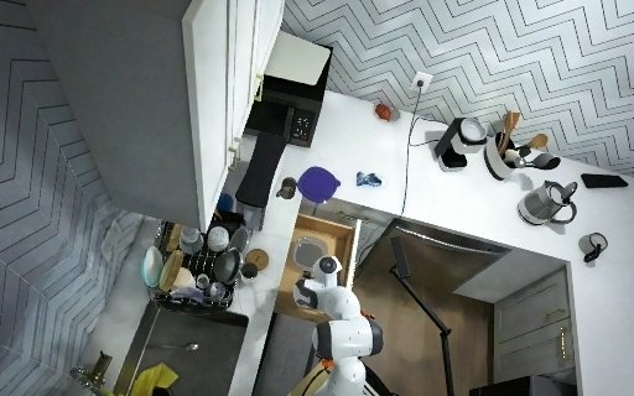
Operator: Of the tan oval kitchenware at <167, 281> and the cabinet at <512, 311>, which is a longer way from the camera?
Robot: cabinet
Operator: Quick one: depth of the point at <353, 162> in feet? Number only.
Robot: 7.6
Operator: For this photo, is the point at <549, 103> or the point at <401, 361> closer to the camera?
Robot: point at <549, 103>
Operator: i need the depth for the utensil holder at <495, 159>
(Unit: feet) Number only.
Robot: 7.8
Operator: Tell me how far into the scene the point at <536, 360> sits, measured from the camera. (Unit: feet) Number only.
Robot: 7.8
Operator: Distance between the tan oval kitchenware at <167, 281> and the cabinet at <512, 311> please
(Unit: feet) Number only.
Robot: 6.6
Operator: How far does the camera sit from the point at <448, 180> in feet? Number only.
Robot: 7.8
